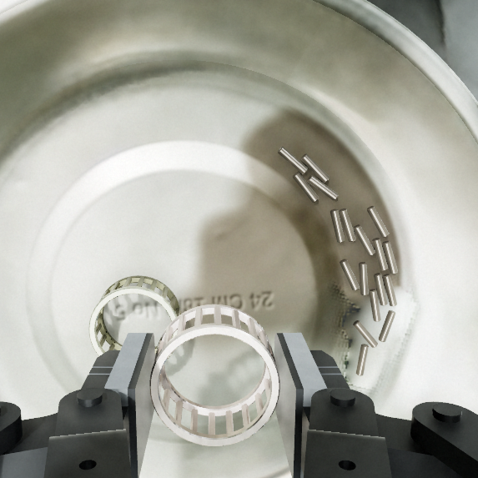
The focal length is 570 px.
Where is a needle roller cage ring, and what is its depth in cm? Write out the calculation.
Position in the image: (267, 354)
Opposite edges: (214, 304), (214, 446)
Size in the image = 446 - 304 = 142 px
Actual size ≈ 3.7 cm
Depth = focal length · actual size / size in the image = 570 · 3.7 / 142 = 14.9 cm
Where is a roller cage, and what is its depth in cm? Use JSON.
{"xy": [108, 294], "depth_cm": 20.7}
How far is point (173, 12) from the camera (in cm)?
18.2
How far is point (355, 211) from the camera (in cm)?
22.3
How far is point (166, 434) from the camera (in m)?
0.241
